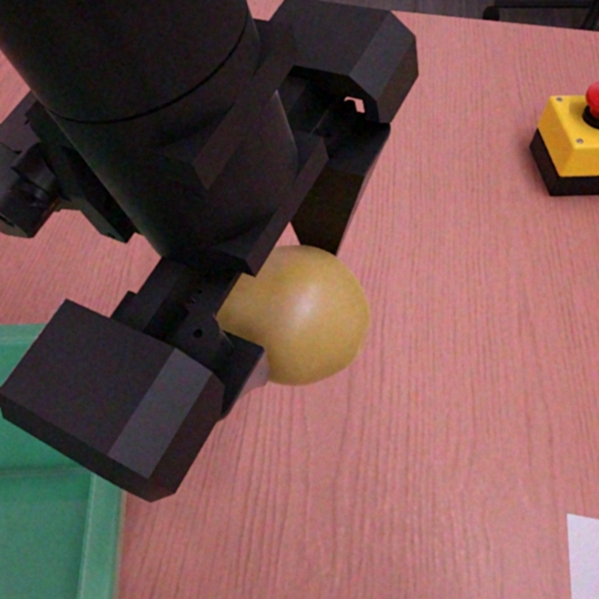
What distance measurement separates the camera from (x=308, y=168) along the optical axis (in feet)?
0.63

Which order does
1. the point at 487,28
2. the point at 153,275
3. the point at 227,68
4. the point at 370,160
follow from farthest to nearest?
the point at 487,28 > the point at 370,160 > the point at 153,275 > the point at 227,68

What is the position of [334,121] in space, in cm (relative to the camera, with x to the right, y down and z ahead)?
(1.3, -6.7, 23.6)

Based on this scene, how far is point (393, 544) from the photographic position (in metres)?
0.38

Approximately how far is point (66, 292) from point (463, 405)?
12.10 inches

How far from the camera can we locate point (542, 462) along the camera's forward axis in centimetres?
41.3

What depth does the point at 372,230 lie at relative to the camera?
527 millimetres

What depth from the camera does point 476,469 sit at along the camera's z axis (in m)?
0.41

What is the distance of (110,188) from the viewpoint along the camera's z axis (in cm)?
17.0

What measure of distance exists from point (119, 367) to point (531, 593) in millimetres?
308

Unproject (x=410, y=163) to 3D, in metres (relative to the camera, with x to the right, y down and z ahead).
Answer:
(0.102, -0.126, 0.577)

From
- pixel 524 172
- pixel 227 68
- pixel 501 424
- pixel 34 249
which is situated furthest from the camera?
pixel 524 172

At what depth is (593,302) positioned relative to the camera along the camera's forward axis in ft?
1.61

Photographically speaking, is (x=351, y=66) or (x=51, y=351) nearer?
(x=51, y=351)

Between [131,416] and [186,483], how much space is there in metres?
0.25

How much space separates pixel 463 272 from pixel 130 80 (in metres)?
0.41

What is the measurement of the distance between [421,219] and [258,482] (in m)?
0.27

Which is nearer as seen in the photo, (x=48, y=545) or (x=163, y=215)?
(x=163, y=215)

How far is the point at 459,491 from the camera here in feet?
1.31

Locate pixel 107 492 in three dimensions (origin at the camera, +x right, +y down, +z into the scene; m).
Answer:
(-0.081, 0.081, 0.263)

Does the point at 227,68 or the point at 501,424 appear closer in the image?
the point at 227,68

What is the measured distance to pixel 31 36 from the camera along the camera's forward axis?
0.12 meters

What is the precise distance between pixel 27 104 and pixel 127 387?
0.12 metres
